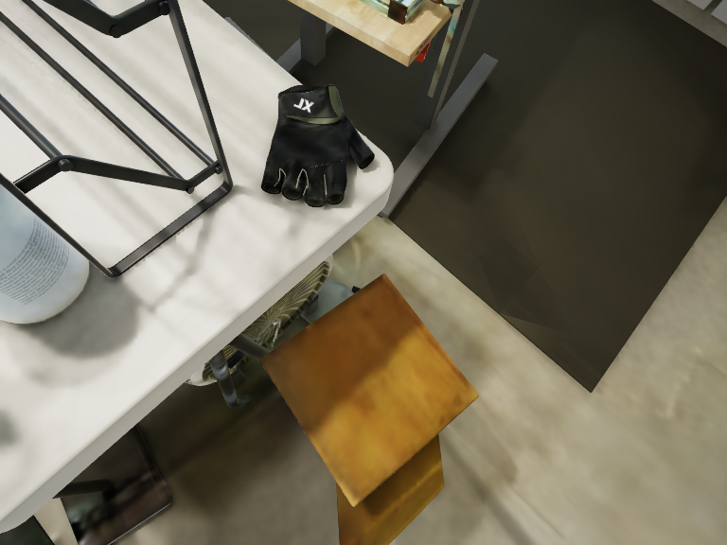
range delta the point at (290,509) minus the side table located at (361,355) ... 0.364 m
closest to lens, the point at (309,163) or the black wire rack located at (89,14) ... the black wire rack located at (89,14)
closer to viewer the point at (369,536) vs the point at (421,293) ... the point at (369,536)
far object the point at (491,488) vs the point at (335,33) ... the point at (335,33)
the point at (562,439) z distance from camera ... 1.316 m
